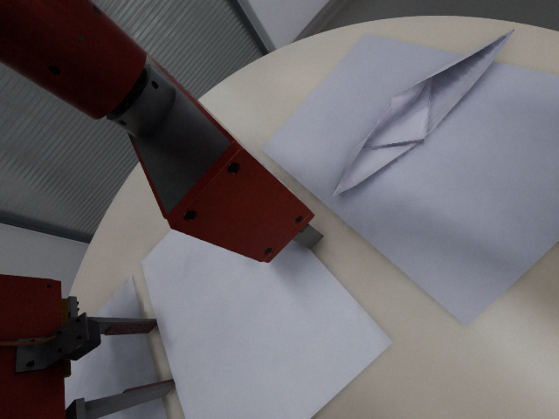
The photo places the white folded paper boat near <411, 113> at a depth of 0.26 m.
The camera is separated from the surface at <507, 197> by 0.20 m.
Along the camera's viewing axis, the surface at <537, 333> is 0.17 m out.
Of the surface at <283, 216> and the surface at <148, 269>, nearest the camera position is the surface at <283, 216>.
